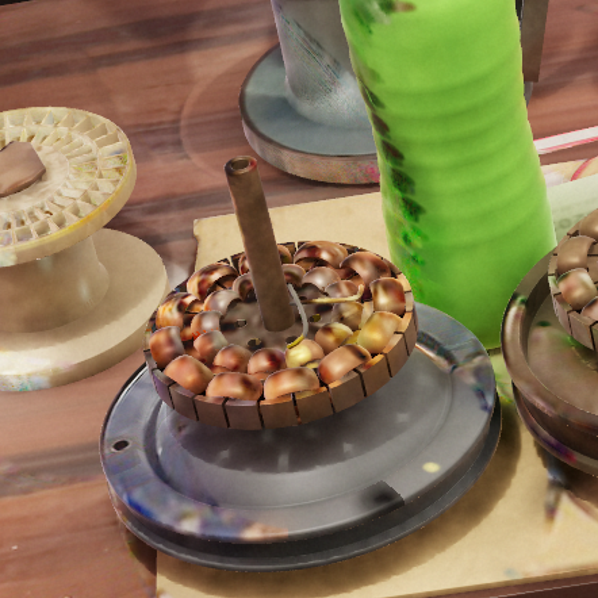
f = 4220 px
- How much distance separates the camera from the wound stator at (333, 338)?
1) 1.93m
2) 0.96m
- 1
- Report the depth value at point (432, 122).
1) 1.98m
2) 0.91m
- 1
- Can you tell how far the beige spool at (6, 324) is from the camera?
1) 15.99m
2) 8.17m
3) 4.17m
4) 2.13m
- 4
- I want to know how far point (532, 375) is from the camera.
1) 1.94m
2) 0.90m
- 1
- What's the spatial distance between point (498, 579) and the beige spool at (6, 324)?
1) 0.73m
2) 0.50m
3) 1.06m
4) 0.34m
- 4
- How far away from the viewer does point (301, 206) sit?
1) 10.34m
2) 2.20m
3) 4.77m
- 2
